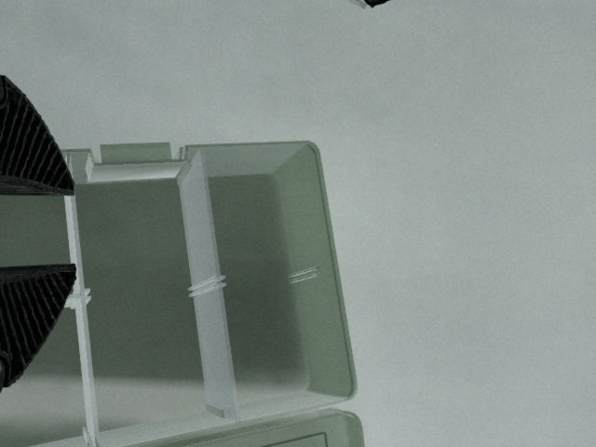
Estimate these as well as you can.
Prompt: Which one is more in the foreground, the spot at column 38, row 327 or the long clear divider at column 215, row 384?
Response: The spot at column 38, row 327.

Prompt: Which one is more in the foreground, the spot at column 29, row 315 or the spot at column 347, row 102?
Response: The spot at column 29, row 315.

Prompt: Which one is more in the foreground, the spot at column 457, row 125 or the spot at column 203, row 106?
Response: The spot at column 203, row 106.

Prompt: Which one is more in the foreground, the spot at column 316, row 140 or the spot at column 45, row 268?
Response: The spot at column 45, row 268.

